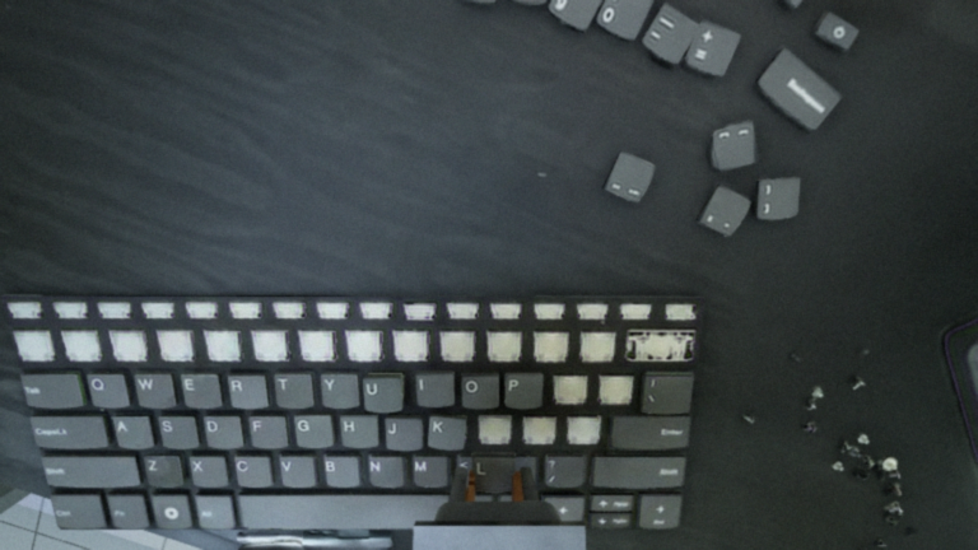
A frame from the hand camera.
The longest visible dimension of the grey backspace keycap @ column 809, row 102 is 3cm.
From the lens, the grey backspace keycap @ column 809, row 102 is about 15cm away.
